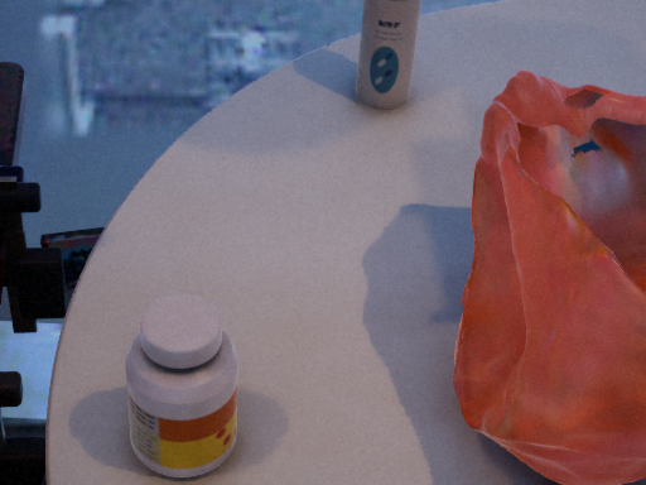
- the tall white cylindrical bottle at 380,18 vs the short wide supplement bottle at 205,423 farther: The tall white cylindrical bottle.
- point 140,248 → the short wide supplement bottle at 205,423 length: 19 centimeters.
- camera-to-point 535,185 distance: 61 centimeters.
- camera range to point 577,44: 101 centimeters.
